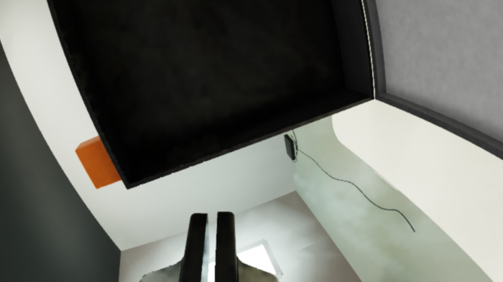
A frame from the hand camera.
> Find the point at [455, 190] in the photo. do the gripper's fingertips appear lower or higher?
lower
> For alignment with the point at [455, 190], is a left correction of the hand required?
no
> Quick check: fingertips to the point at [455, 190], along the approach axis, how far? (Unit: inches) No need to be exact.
roughly 2 in
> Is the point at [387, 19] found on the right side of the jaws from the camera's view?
yes
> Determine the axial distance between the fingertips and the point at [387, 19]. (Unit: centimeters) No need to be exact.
roughly 7 cm
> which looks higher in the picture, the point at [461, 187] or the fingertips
the point at [461, 187]
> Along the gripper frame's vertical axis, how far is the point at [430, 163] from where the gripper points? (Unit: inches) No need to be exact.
down by 1 in
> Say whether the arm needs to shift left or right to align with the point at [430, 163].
right
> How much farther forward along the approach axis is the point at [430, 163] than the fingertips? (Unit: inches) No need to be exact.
roughly 4 in
